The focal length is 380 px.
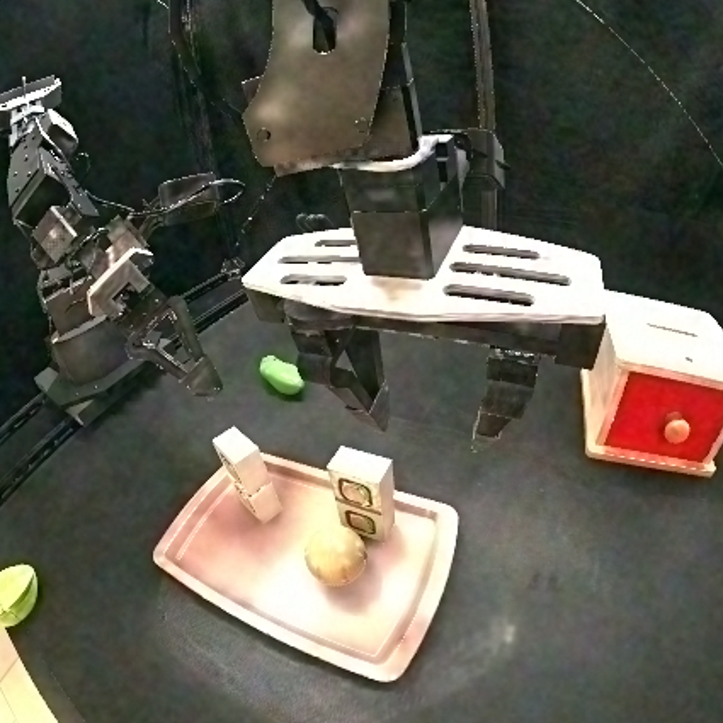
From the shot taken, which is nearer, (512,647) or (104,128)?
(512,647)

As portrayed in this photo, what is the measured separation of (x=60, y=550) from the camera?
0.853 feet

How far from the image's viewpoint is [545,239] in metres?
0.523

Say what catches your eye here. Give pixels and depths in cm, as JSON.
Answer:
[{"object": "light green produce", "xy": [4, 584], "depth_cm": 18.4}, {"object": "small white block", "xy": [254, 473], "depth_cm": 25.7}, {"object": "wooden box", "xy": [647, 388], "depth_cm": 24.6}]

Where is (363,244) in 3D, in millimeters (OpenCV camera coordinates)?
(0, -42, 130)

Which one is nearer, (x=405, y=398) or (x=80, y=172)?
(x=405, y=398)

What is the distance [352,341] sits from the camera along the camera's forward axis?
8.15 inches

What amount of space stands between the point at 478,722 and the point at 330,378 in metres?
0.217

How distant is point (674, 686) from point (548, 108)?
2.136 ft

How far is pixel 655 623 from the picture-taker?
0.514 feet

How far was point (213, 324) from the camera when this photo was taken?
645mm

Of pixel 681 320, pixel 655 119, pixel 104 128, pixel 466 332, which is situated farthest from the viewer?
pixel 104 128

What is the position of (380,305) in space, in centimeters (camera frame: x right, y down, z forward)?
(0.6, -1.9, 12.5)

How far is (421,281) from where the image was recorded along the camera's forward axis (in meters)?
0.130

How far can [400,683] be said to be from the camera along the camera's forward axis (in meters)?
0.168

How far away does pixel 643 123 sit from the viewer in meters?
0.348

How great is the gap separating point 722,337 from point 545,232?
32.5cm

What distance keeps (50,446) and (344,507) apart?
1.460 ft
